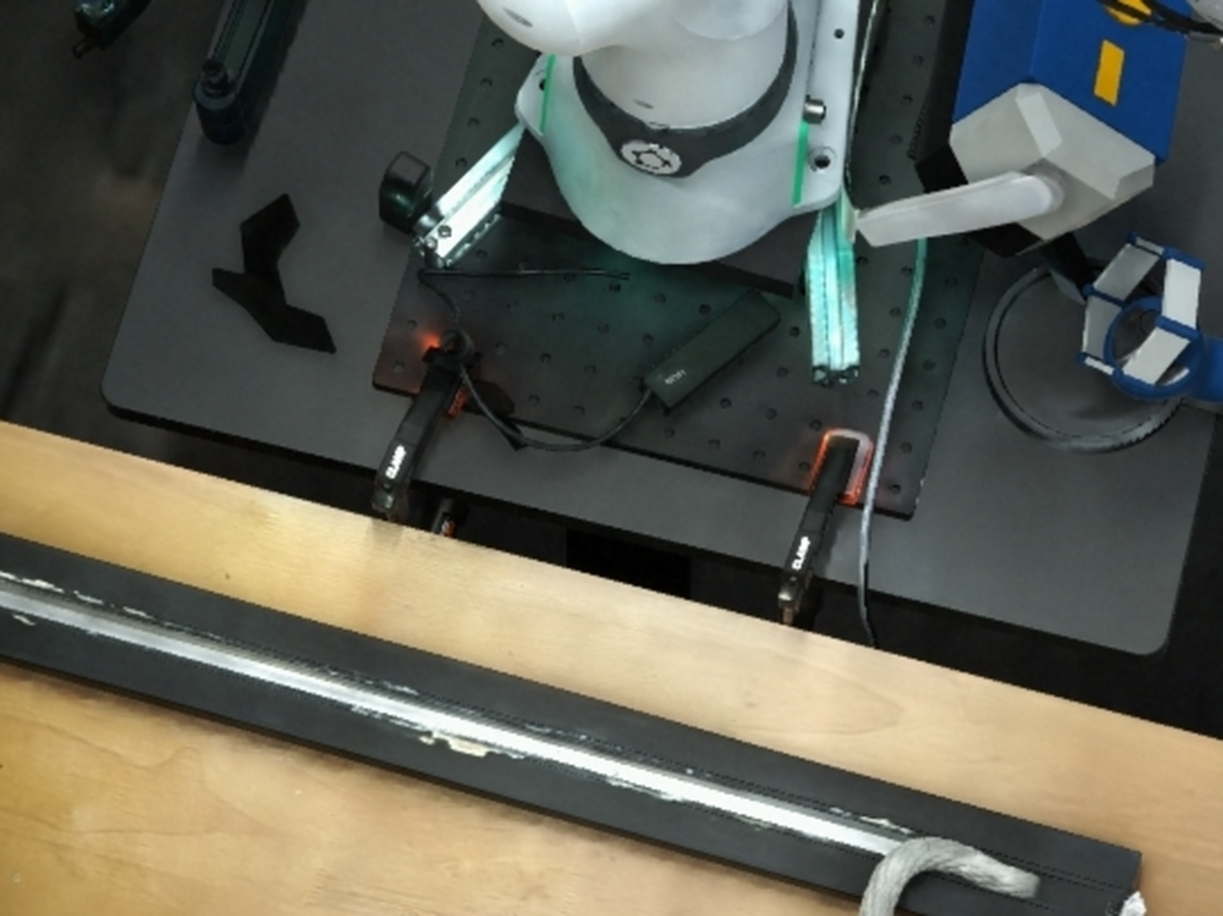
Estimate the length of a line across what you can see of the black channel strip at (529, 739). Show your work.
True span ≈ 7.1 cm
Edge pixels: (511, 805), (545, 684)
Apparent span = √((545 - 511)² + (805 - 684)²) = 126 px
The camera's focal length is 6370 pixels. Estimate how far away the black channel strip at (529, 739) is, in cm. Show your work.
Depth = focal length · true span / apparent span = 6370 · 7.1 / 126 = 358.9 cm
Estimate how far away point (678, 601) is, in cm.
344.4
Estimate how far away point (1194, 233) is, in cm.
352.4
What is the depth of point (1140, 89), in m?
3.341
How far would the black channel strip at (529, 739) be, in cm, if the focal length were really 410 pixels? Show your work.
Depth = focal length · true span / apparent span = 410 · 7.1 / 126 = 23.1 cm
